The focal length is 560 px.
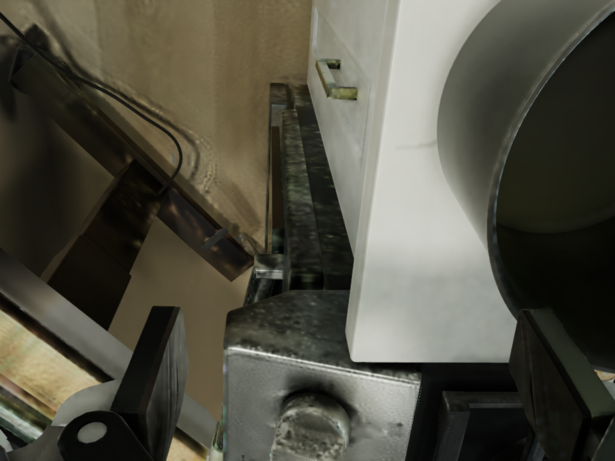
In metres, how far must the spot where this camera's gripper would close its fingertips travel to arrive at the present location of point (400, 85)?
0.16

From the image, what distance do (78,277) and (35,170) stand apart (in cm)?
60.1

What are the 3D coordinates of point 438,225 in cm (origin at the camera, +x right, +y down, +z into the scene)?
(7.6, -0.3, 32.3)

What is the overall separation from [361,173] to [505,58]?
0.765ft

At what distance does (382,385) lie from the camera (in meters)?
0.37

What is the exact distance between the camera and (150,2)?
3.595 feet

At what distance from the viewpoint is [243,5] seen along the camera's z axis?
1109 millimetres

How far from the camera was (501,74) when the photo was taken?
0.21 meters

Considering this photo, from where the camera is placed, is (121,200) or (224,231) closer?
(121,200)

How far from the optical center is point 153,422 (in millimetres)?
114

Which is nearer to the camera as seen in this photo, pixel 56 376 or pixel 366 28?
pixel 366 28

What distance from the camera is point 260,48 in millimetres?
1149

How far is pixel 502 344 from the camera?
36.6 cm

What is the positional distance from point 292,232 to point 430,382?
230 mm

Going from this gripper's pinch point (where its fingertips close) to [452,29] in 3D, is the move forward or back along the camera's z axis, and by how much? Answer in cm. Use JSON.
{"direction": "forward", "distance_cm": 11.6}

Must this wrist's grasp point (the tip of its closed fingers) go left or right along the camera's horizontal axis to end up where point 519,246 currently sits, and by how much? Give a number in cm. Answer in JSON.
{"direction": "right", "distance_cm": 10.3}

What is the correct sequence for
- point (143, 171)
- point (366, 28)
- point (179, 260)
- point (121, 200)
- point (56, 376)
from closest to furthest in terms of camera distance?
point (366, 28), point (56, 376), point (121, 200), point (143, 171), point (179, 260)

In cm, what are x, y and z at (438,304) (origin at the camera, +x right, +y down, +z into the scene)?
(8.2, 4.6, 34.8)

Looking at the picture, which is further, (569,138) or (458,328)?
(458,328)

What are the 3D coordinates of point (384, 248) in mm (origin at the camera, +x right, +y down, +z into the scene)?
(45, 10, 328)

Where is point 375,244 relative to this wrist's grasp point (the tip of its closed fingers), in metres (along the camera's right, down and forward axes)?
(0.028, -0.013, 0.169)

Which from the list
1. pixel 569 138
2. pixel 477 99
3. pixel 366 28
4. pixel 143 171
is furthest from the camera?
pixel 143 171

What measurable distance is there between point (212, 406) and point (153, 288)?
1.370 feet

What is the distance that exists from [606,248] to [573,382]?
21.7 cm

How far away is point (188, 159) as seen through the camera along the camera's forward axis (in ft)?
4.09

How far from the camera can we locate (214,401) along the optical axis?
5.167 ft

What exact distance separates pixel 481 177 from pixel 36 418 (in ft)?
1.89
